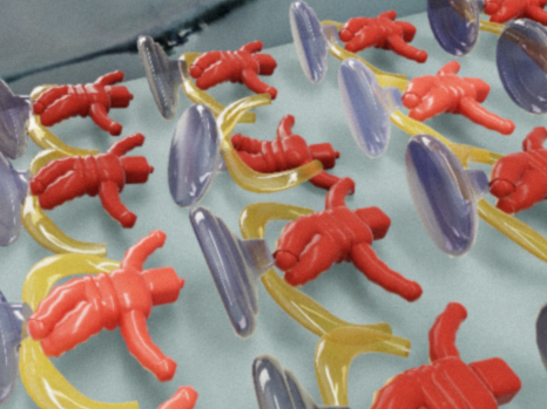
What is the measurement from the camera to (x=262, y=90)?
0.241 m

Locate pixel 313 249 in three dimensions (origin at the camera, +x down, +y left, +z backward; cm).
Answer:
(1.2, -1.1, -15.8)

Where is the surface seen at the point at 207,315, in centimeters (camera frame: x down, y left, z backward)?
(3.3, 1.9, -17.1)

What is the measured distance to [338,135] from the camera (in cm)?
23.7

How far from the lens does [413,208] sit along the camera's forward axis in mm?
201

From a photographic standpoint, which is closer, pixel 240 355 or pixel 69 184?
pixel 240 355

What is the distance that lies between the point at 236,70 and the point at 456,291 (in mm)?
132

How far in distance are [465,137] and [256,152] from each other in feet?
0.267

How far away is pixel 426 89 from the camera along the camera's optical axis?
0.708ft

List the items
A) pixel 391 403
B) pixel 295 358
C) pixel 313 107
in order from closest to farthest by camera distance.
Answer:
pixel 391 403
pixel 295 358
pixel 313 107

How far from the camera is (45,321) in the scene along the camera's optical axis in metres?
0.144

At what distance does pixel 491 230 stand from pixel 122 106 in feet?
0.514

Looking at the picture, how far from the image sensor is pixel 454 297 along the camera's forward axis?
0.171 m

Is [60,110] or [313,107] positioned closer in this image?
[60,110]

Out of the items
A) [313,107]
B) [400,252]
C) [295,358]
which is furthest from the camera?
[313,107]

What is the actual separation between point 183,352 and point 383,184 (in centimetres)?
9.4

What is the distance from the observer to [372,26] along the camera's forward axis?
0.261 metres

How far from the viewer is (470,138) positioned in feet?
0.748

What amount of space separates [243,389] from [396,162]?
10.7 cm

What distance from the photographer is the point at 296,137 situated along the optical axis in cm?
21.8

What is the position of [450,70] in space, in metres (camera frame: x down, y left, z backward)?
(-0.054, -0.071, -0.237)

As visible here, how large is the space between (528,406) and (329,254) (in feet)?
0.192
